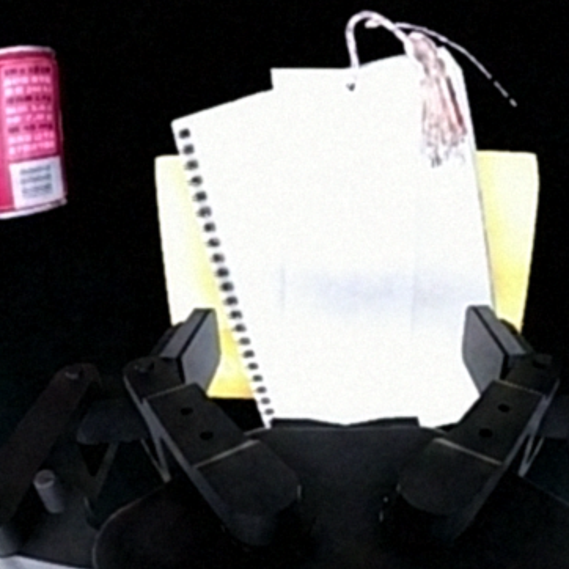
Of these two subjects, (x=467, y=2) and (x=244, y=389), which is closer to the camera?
(x=467, y=2)

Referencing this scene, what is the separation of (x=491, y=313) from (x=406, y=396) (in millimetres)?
132

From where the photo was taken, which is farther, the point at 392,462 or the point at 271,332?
the point at 271,332

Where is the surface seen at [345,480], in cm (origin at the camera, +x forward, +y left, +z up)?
(7.1, -1.0, -3.4)

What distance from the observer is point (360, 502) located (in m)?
0.066

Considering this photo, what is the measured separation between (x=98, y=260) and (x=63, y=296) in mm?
41

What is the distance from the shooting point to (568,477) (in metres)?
0.287

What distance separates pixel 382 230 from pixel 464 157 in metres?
0.055

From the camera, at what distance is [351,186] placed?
20.7cm

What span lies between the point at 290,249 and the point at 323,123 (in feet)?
0.213

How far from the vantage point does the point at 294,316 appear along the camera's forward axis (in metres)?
0.233

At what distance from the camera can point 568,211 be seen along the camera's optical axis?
0.214m

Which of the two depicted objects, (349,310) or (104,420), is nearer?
(104,420)

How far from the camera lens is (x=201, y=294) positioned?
0.247m

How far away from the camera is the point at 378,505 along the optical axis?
64 mm

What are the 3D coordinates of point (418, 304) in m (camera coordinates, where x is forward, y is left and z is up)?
(0.226, -0.072, -0.011)

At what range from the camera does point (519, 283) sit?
0.226m
